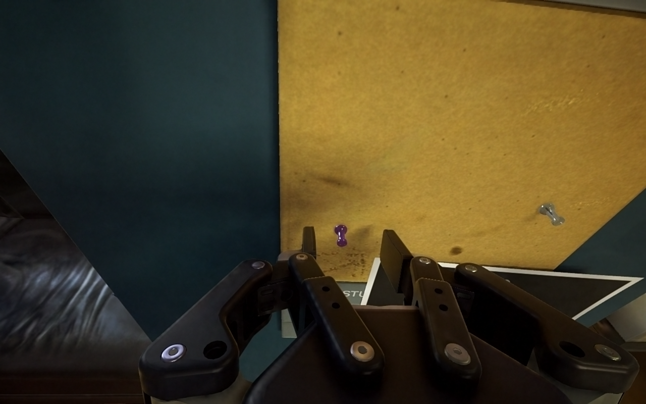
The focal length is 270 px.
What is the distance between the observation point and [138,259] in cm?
22.5

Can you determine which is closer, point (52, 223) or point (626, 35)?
point (626, 35)

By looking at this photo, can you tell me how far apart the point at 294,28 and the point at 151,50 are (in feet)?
0.229

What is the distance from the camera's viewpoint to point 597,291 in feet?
0.763

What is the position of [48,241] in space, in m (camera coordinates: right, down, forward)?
(-1.209, 0.175, 1.198)

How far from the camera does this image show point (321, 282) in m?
0.097

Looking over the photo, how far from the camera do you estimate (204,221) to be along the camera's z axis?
0.659 ft

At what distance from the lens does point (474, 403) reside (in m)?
0.064

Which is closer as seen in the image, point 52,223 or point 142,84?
point 142,84

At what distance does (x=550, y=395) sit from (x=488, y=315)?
0.173 ft

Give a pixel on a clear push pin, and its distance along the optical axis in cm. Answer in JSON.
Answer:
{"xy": [549, 210], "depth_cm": 17.5}

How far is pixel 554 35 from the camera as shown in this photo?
11.4cm

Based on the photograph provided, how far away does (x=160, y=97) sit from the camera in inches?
5.52

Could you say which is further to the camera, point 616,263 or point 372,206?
point 616,263

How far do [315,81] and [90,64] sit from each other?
10.7 cm

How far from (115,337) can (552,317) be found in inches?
48.24

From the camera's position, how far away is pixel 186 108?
0.145m

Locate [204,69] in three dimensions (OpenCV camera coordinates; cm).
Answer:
(-5.8, -6.5, 13.2)
